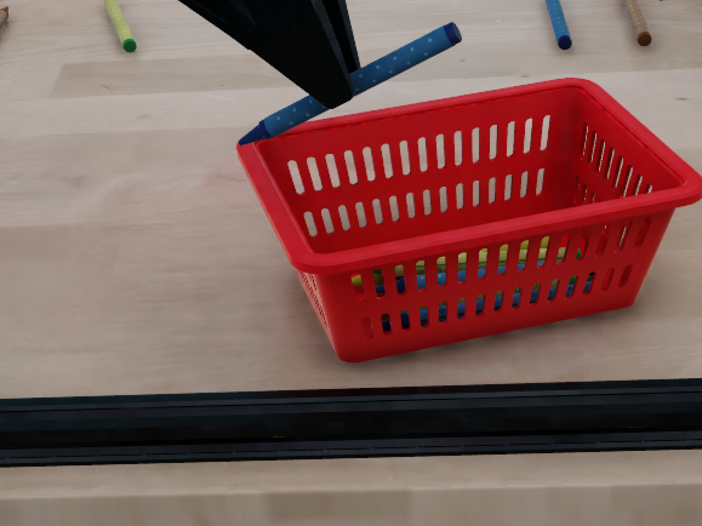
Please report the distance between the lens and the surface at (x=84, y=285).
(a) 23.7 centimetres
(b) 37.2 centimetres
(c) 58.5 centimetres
c
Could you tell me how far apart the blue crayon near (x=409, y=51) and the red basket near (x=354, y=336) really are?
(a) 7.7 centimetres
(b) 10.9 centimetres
b
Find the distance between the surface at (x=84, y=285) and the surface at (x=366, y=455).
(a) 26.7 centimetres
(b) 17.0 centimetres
b
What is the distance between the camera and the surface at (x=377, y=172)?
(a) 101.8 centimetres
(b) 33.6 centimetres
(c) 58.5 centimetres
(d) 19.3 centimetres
c
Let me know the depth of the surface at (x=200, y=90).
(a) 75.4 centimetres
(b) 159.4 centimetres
a
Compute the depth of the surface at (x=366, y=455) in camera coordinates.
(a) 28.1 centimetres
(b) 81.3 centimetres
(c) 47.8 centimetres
c
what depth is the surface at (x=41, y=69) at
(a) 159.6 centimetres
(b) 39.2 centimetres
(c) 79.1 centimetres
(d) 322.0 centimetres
c
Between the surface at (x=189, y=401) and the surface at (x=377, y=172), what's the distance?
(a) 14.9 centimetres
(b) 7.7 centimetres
a
